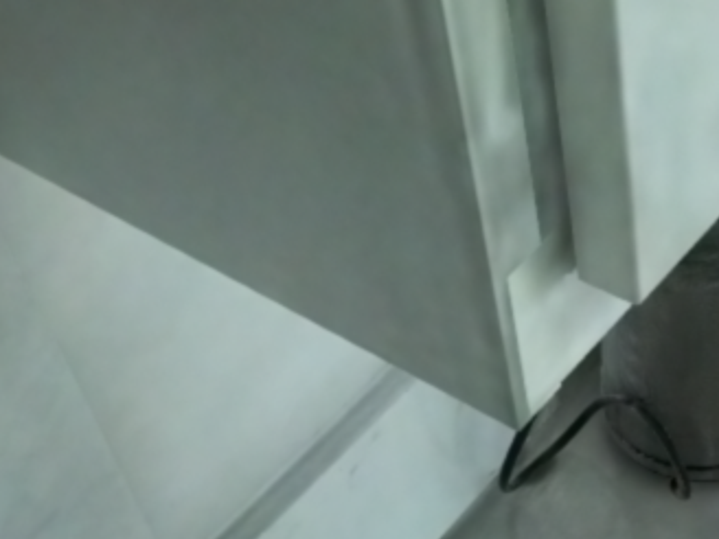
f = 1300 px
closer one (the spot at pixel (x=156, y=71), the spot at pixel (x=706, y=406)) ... spot at pixel (x=156, y=71)
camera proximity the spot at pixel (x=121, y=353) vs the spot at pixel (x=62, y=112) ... spot at pixel (x=62, y=112)
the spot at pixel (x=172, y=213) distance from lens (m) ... 0.41
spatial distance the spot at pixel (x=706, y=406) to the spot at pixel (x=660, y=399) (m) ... 0.03
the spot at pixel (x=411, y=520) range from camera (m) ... 0.87
